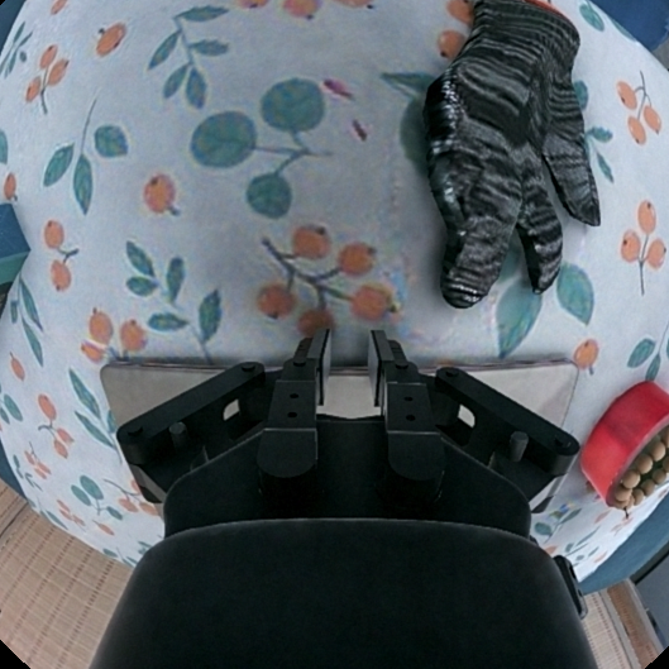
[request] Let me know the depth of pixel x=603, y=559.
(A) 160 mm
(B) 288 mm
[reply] (B) 288 mm
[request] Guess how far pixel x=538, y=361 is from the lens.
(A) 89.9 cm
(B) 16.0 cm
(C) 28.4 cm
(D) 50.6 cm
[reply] (B) 16.0 cm
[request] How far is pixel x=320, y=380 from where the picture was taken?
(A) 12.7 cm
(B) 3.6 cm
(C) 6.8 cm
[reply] (A) 12.7 cm
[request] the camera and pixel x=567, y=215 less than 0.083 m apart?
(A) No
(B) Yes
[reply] (A) No
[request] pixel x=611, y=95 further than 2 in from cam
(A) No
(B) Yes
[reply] (B) Yes
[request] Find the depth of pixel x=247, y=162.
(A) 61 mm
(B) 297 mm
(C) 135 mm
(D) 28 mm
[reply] (C) 135 mm
